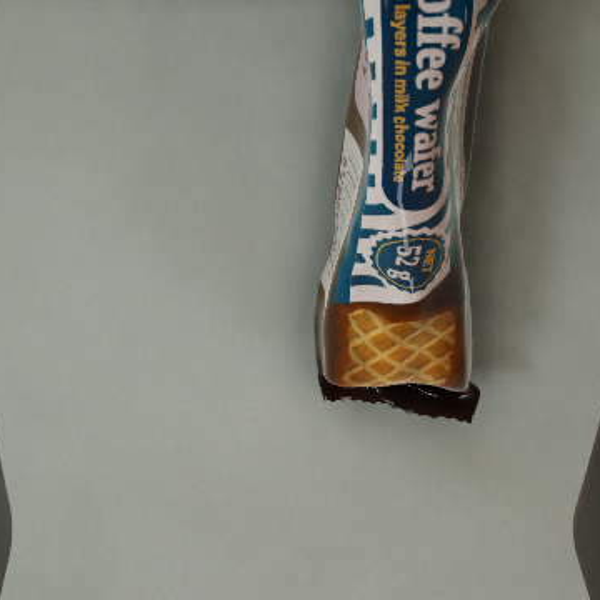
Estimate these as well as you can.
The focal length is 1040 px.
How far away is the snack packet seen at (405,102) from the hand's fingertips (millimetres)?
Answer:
67
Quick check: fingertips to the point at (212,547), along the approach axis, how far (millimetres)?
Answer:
93
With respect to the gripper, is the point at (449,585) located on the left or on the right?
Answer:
right
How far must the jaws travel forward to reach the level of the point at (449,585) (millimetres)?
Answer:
92
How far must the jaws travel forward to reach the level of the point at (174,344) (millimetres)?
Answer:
95
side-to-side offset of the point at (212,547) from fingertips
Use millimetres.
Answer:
left by 15
